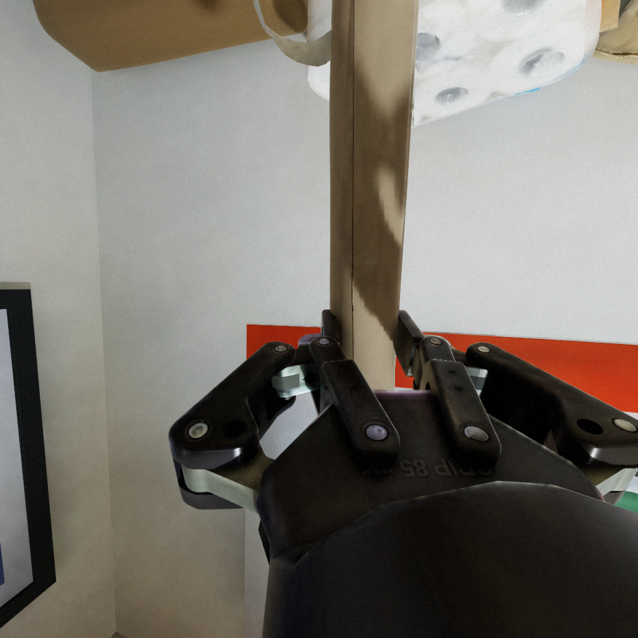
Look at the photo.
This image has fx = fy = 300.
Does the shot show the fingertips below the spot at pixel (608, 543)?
no

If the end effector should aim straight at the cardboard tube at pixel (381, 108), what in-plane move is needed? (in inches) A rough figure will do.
0 in to the right, then 4 in up

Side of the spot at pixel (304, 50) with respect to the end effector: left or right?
left

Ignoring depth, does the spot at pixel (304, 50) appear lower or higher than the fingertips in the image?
higher

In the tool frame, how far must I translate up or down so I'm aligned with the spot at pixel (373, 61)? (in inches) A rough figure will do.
5 in up

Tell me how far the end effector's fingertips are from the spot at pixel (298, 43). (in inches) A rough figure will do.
8 in

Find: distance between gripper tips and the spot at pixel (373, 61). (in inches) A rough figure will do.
5 in

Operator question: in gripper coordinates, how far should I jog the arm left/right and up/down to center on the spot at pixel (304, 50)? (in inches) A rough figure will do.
1 in to the left, then 6 in up

